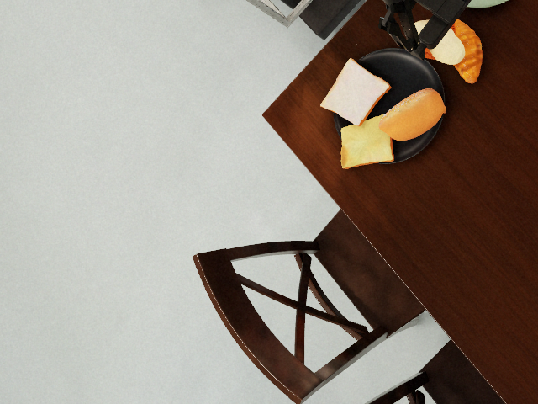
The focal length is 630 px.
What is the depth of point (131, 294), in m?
2.596
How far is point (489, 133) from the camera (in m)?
1.307
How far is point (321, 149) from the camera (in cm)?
145.8
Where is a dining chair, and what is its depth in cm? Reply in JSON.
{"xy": [359, 278], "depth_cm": 176.7}
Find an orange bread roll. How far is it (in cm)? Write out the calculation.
Pixel: (416, 114)
Opposite edges: (385, 133), (441, 98)
Size in pixels = √((441 - 385)² + (133 - 98)²) = 66 px
Real size ≈ 13.6 cm
Depth = focal length · real size / size in pixels = 630 · 13.6 / 66 = 129.8 cm
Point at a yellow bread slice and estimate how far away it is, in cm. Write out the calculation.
Pixel: (376, 144)
Opposite edges: (362, 124), (368, 164)
Size in pixels = √((368 - 362)² + (164 - 124)²) = 40 px
Real size ≈ 9.1 cm
Depth = focal length · real size / size in pixels = 630 · 9.1 / 40 = 143.3 cm
